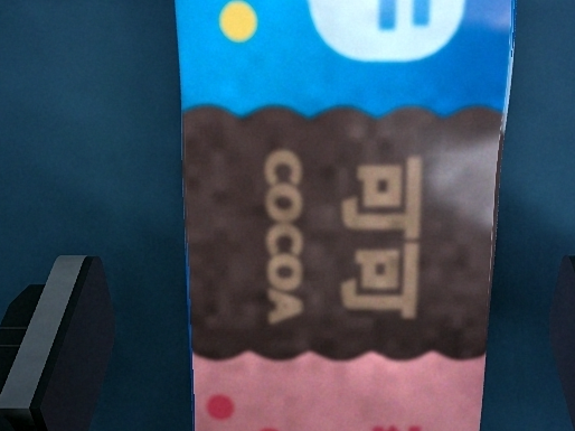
left or right from the fingertips to the surface at column 133, row 230: Left.
the surface at column 154, row 348 horizontal side vs hand: Left.
fingertip approach offset of the surface at column 154, row 348: 0.5 in.
